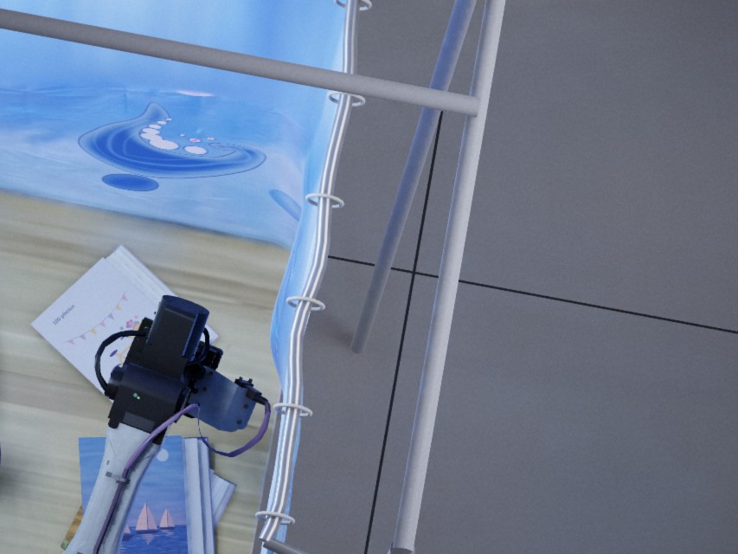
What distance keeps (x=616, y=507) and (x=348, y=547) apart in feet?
1.32

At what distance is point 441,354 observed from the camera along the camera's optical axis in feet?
10.40

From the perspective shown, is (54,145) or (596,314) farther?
(596,314)

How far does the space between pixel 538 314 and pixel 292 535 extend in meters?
0.50

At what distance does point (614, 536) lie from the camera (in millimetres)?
5271

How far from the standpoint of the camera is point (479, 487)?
5.27 meters

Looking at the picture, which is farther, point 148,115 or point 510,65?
point 510,65

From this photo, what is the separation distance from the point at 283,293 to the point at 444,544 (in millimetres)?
1258

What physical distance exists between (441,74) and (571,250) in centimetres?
133.7

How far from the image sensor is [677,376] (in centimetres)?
534.4

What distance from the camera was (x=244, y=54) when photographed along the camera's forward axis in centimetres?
321.5

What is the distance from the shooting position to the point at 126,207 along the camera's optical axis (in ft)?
14.85

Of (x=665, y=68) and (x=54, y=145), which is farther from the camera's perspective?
(x=665, y=68)

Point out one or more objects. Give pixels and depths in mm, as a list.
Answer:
- landscape photo album (220, 494): 4478 mm

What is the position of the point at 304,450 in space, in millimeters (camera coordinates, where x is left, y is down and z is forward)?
(96, 256, 5268)

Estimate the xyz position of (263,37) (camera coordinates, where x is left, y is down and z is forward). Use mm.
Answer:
(111, -252, 3755)

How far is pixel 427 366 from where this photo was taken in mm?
3166

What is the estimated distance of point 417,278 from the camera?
535.3 cm
